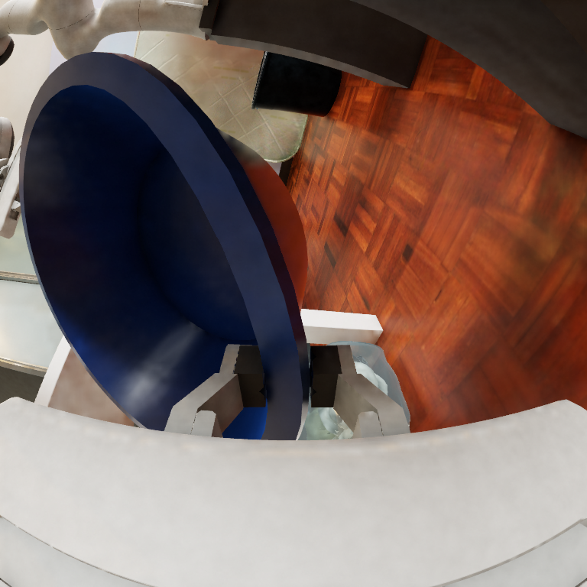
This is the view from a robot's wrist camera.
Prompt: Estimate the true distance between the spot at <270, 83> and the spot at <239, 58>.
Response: roughly 460 mm

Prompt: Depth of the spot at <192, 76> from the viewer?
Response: The spot at <192, 76> sits about 1069 mm away.

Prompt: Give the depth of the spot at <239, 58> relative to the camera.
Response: 1052 mm or so.

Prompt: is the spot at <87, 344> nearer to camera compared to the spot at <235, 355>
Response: no

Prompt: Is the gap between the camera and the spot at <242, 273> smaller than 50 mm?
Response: no

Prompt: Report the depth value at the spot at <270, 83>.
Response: The depth is 835 mm.

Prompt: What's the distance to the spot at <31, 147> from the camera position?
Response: Around 124 mm.

